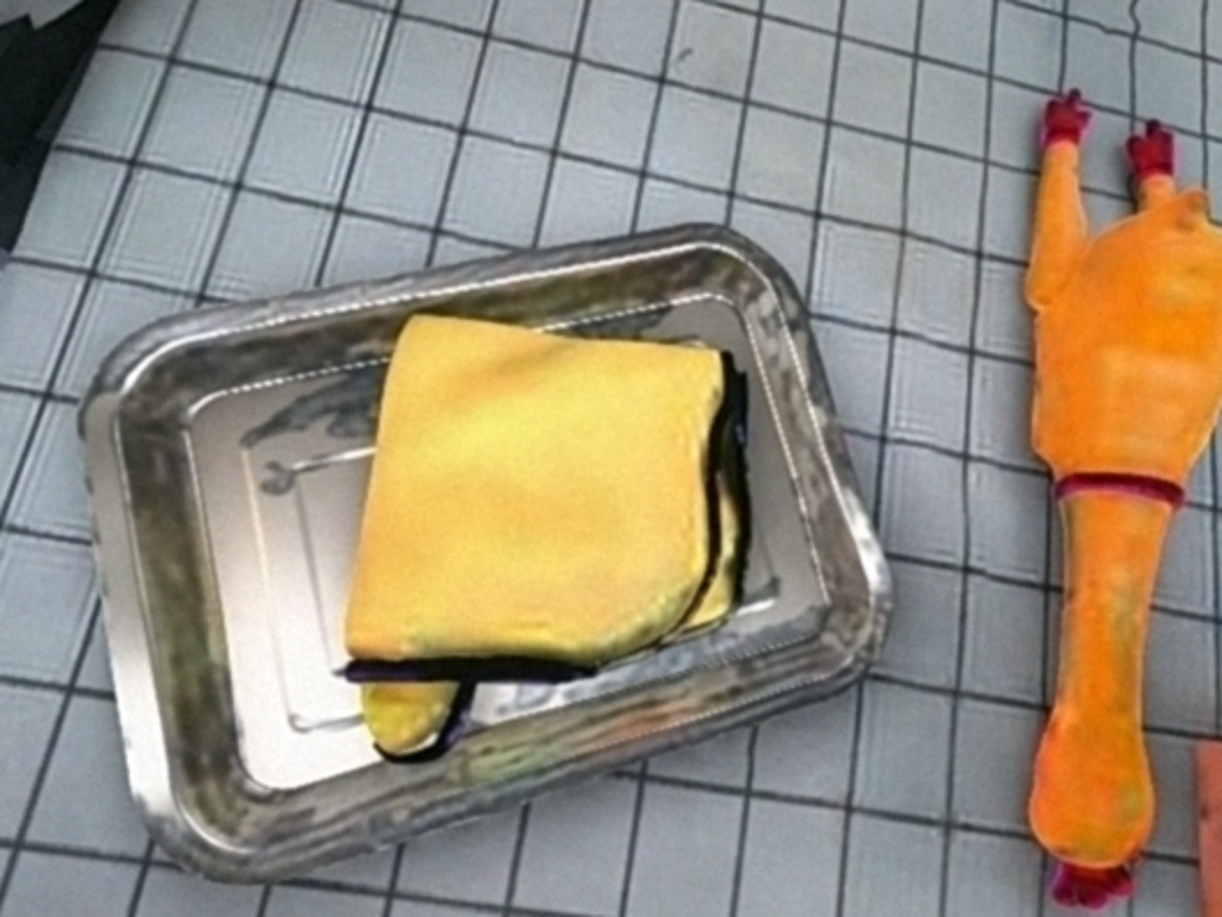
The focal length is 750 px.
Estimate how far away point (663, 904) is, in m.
0.26
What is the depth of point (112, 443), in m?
0.24
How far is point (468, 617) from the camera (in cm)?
22.8
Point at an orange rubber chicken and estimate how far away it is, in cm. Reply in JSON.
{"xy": [1128, 302], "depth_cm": 27.4}
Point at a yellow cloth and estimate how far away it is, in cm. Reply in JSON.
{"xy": [538, 489], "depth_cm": 23.6}
